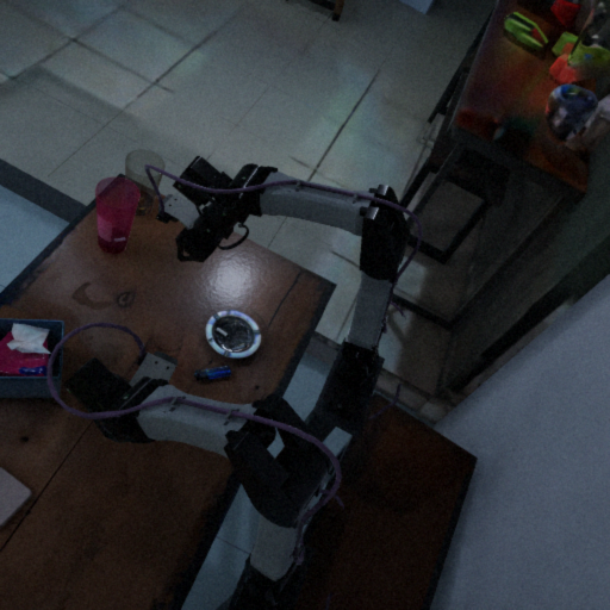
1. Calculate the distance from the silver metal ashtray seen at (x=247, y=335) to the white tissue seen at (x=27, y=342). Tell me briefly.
Best guess: 0.43 meters.
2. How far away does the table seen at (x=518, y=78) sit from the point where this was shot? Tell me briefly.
1.99 meters or so.
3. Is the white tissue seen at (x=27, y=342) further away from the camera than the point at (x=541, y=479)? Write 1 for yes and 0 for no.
0
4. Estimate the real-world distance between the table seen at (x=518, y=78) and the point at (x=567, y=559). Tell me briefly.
Roughly 1.50 meters in a straight line.
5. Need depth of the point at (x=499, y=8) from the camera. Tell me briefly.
The point at (x=499, y=8) sits about 2.26 meters away.
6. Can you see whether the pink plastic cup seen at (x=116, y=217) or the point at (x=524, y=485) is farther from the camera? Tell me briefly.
It would be the point at (x=524, y=485).
